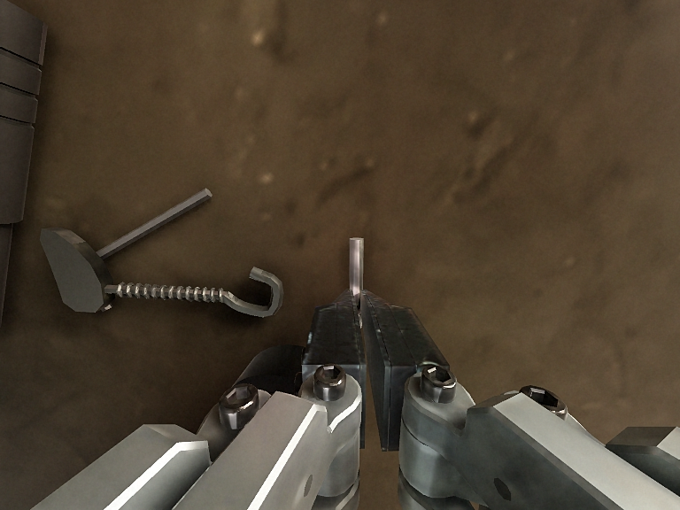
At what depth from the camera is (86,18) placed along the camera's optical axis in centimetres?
9.1

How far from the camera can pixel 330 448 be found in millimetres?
32

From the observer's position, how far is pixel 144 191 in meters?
0.105

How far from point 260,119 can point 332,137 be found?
0.030 metres

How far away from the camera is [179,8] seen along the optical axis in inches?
3.55

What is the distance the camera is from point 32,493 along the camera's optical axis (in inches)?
5.60

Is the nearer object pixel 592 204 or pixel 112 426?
pixel 592 204

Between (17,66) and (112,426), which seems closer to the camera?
(17,66)

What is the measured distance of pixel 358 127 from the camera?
0.325 ft

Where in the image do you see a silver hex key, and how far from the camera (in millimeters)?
(158, 223), 104 millimeters

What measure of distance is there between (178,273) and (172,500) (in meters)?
0.109

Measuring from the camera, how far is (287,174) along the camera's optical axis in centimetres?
10.3

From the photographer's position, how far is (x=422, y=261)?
0.112 m

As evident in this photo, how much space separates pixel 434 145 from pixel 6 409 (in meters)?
0.253

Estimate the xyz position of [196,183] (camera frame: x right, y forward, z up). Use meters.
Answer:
(-0.062, 0.104, 0.031)

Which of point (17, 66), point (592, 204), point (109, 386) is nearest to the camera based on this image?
point (17, 66)

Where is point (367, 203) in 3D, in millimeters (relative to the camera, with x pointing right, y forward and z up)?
(12, 106, 23)
